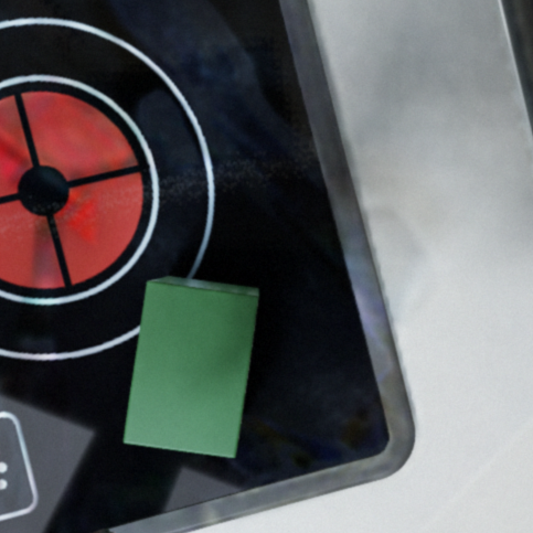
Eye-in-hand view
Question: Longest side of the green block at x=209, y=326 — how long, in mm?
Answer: Roughly 43 mm at its longest.

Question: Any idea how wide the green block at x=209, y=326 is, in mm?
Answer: Somewhere near 26 mm.

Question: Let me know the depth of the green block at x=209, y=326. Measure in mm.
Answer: About 197 mm from the camera.

